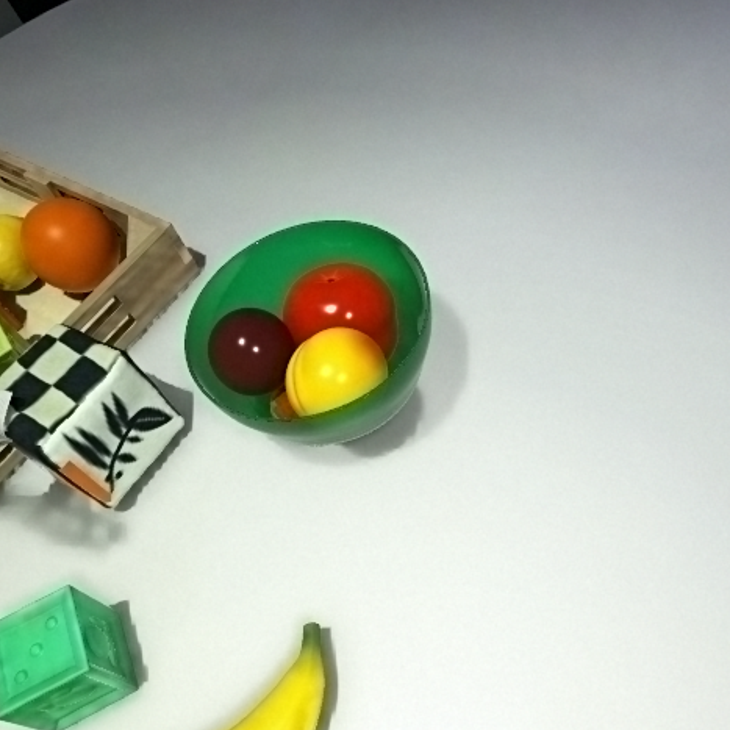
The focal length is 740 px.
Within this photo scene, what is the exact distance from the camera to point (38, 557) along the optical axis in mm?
499

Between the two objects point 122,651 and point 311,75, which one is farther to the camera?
point 311,75

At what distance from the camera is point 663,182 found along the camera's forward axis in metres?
0.562

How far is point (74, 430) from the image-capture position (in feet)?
1.486

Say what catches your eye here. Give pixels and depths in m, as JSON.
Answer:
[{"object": "orange fruit", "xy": [67, 233], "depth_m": 0.579}, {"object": "dark fruit", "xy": [246, 341], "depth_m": 0.451}, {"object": "green cube", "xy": [74, 636], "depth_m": 0.399}]

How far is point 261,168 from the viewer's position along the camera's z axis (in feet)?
2.228

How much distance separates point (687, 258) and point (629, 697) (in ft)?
1.009

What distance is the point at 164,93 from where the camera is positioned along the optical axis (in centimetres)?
77.8

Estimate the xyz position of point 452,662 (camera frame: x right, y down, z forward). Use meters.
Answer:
(0.049, 0.166, 0.393)

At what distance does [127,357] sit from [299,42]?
0.441 metres

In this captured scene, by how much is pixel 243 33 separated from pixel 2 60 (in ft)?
0.911

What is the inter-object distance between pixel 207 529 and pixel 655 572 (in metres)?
0.279

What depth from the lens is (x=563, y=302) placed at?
51.9 centimetres

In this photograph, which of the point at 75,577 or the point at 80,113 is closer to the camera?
the point at 75,577

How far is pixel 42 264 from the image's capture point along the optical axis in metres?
0.585

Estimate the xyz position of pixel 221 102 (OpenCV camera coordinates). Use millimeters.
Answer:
(-133, -245, 749)

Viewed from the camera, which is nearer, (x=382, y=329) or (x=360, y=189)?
(x=382, y=329)

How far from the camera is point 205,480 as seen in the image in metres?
0.503
